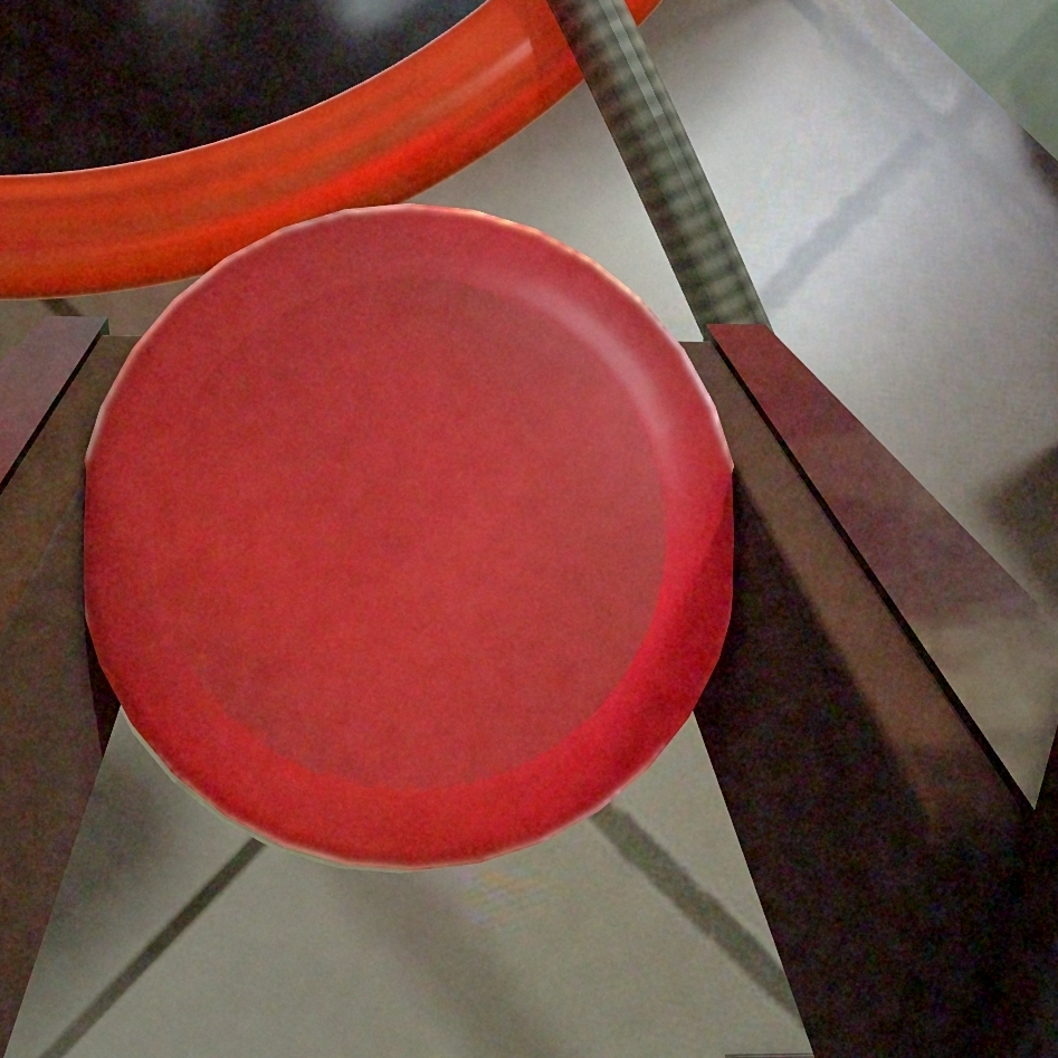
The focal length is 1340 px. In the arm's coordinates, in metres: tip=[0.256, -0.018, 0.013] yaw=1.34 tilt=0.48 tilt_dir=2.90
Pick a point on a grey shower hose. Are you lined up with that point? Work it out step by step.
Grey shower hose: pixel (656, 174)
Going straight down, the gripper lands at: (396, 505)
Offset right in the picture ≈ 0.048 m
Offset up in the picture ≈ 0.064 m
Picture right, in the arm's axes = (cos(yaw), sin(yaw)) = (cos(1.34), sin(1.34)) = (0.229, 0.973)
Picture up, in the arm's axes = (-sin(yaw), cos(yaw)) = (-0.973, 0.229)
Move = offset right * picture right + offset up * picture up = 0.048 * (0.229, 0.973) + 0.064 * (-0.973, 0.229) = (-0.051, 0.061) m
New position = tip + move = (0.256, -0.018) + (-0.051, 0.061) = (0.205, 0.043) m
Length of the move = sqrt((-0.051)^2 + 0.061^2) = 0.080 m
Lined up (within 0.02 m)? 0.080 >= 0.02, so no
